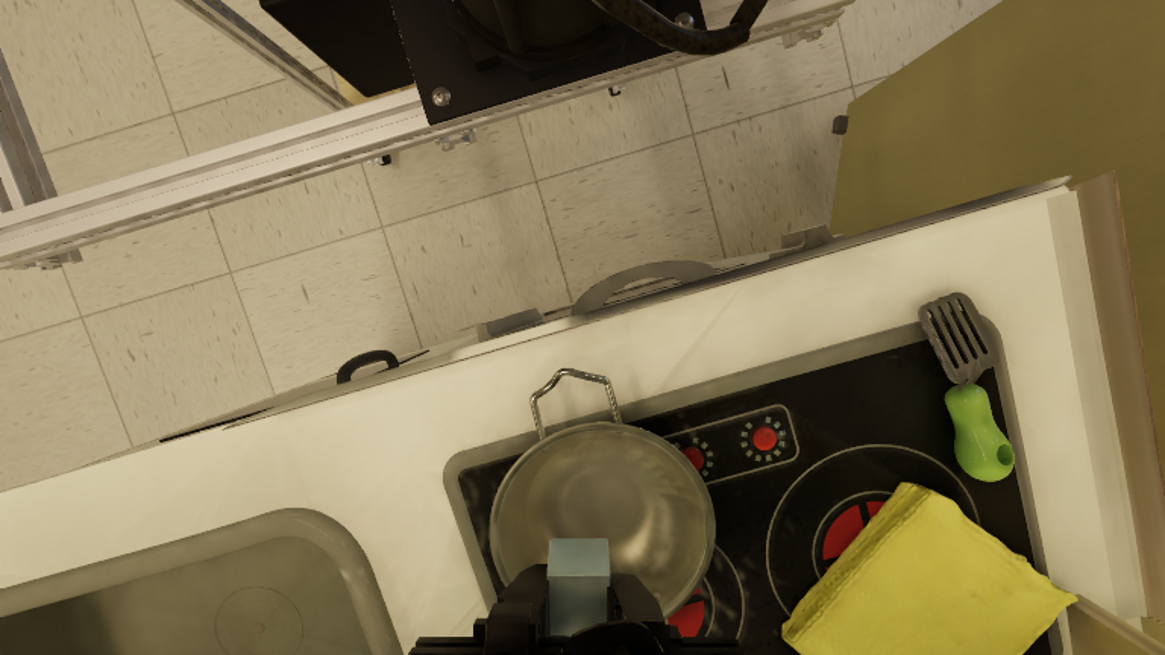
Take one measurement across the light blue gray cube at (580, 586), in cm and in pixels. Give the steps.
Real span: about 2.2 cm
Endpoints: (549, 586), (609, 586)
Apparent span = 609 - 549 = 60 px
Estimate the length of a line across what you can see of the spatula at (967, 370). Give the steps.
Real span: about 8.6 cm
Endpoints: (947, 294), (997, 480)
Apparent span = sqrt((997 - 947)^2 + (480 - 294)^2) = 193 px
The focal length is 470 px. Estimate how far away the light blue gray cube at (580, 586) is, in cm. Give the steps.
Distance from the camera = focal length * real span / apparent span = 470 * 2.2 / 60 = 17.2 cm
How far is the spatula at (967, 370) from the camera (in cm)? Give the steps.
Distance from the camera = focal length * real span / apparent span = 470 * 8.6 / 193 = 20.9 cm
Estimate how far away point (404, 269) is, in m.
0.901
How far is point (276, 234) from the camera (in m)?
0.895
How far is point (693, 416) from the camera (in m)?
0.230
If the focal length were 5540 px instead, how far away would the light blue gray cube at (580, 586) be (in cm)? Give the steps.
Distance from the camera = focal length * real span / apparent span = 5540 * 2.2 / 60 = 203.1 cm
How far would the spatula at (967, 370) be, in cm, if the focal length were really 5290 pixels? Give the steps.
Distance from the camera = focal length * real span / apparent span = 5290 * 8.6 / 193 = 235.7 cm
